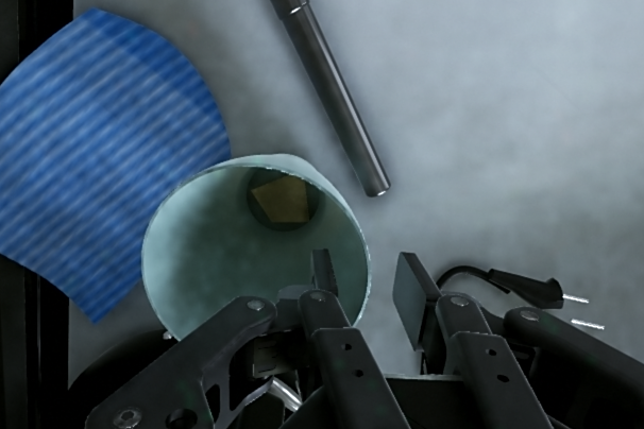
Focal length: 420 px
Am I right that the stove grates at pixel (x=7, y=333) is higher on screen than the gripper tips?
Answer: no
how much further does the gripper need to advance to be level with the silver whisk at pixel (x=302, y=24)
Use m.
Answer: 0.095
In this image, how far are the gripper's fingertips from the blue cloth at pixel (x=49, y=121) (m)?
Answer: 0.197
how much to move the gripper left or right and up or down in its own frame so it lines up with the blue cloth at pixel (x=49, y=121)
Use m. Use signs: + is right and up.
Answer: -0.165, 0.048
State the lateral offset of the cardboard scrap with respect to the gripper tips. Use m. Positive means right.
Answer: -0.028
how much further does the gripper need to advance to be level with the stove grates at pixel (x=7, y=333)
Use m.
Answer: 0.098
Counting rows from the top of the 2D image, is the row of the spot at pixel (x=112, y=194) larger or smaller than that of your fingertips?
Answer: smaller
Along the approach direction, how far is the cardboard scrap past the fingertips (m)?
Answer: 0.111
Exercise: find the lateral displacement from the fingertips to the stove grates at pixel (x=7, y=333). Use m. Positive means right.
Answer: -0.229
